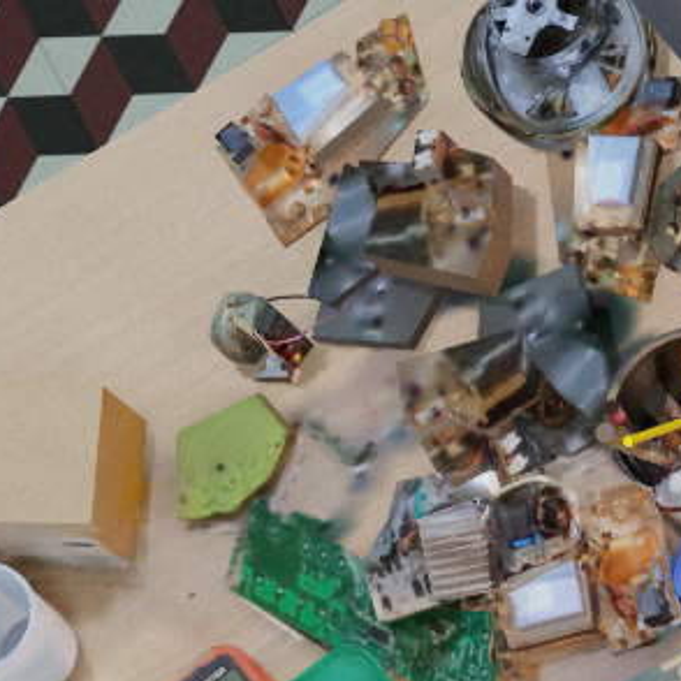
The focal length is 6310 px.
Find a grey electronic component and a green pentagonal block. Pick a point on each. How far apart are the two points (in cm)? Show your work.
Grey electronic component: at (422, 545), depth ≈ 449.0 cm
Green pentagonal block: at (209, 478), depth ≈ 460.6 cm
Offset in the image plane ≈ 16.6 cm
Depth offset = 460.6 − 449.0 = 11.6 cm
Distance = √(offset in the image plane² + depth offset²) = √(16.6² + 11.6²) = 20.3 cm
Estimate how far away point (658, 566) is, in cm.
449.4
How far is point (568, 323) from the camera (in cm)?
454.7
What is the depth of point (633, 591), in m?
4.495
